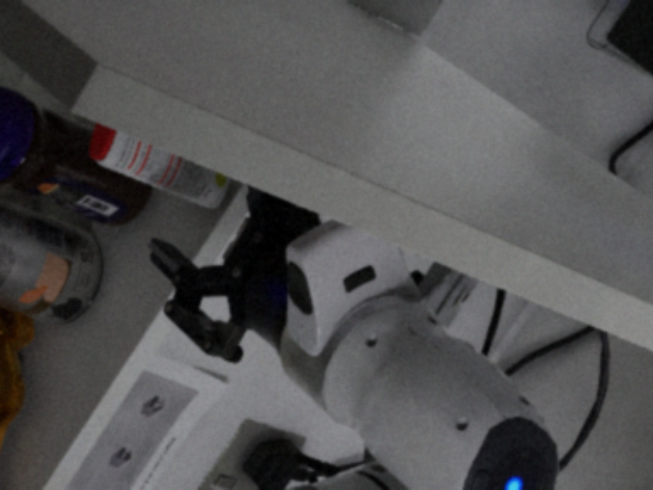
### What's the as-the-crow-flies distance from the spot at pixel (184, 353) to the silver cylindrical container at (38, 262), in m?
0.44

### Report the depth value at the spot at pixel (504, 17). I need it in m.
2.23

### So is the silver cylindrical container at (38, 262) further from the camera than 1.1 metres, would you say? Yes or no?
yes

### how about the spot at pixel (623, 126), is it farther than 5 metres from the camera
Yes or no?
no

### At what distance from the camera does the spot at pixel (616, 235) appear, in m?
1.27

